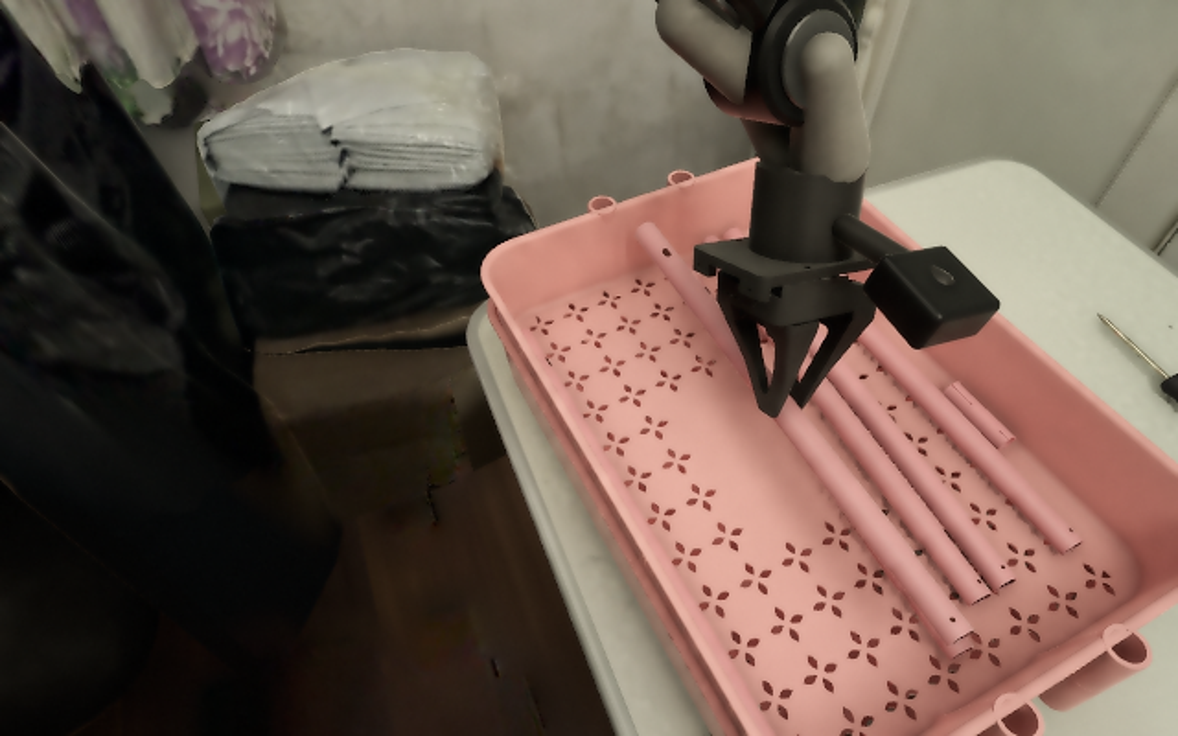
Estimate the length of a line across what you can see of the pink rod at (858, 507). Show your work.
True size ≈ 14.8 cm
Endpoints: (782, 410), (962, 640)
Apparent size = sqrt((962 - 782)^2 + (640 - 410)^2) = 292 px
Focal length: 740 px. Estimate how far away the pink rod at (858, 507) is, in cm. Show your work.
Distance = focal length * true size / apparent size = 740 * 14.8 / 292 = 37.5 cm
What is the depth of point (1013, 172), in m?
0.761
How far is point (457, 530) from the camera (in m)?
1.265
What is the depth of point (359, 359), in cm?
113.6
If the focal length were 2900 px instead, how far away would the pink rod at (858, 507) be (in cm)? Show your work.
Distance = focal length * true size / apparent size = 2900 * 14.8 / 292 = 147.0 cm
